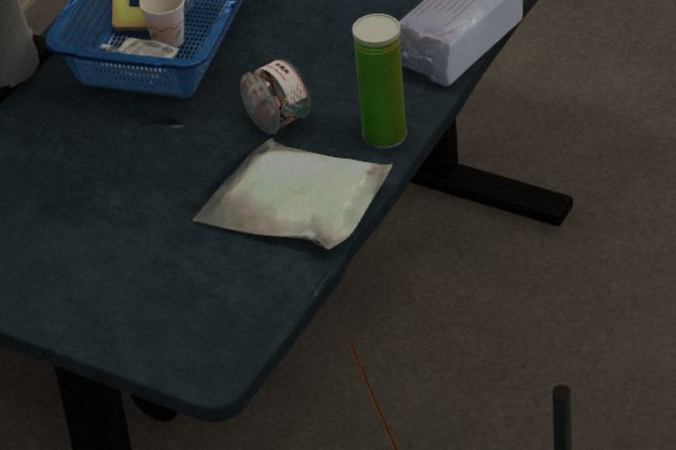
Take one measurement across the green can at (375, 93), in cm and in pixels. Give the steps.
Real size ≈ 6.6 cm
Opposite edges: (358, 95), (403, 91)
Size in the image = √((403 − 358)² + (95 − 91)²) = 45 px
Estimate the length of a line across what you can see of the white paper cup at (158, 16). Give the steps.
Real size ≈ 6.2 cm
Opposite edges: (144, 16), (183, 17)
Size in the image = √((183 − 144)² + (17 − 16)²) = 39 px
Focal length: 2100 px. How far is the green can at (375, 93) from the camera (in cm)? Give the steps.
Distance from the camera = focal length × real size / size in the image = 2100 × 6.6 / 45 = 308.0 cm
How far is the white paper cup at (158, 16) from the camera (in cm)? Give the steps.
Distance from the camera = focal length × real size / size in the image = 2100 × 6.2 / 39 = 333.8 cm
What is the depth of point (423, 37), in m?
3.189
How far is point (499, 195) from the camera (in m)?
4.062
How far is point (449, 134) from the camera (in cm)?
405.7
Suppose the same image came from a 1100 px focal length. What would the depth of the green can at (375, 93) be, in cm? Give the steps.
Distance from the camera = focal length × real size / size in the image = 1100 × 6.6 / 45 = 161.3 cm
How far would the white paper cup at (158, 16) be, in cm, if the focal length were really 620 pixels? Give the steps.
Distance from the camera = focal length × real size / size in the image = 620 × 6.2 / 39 = 98.6 cm
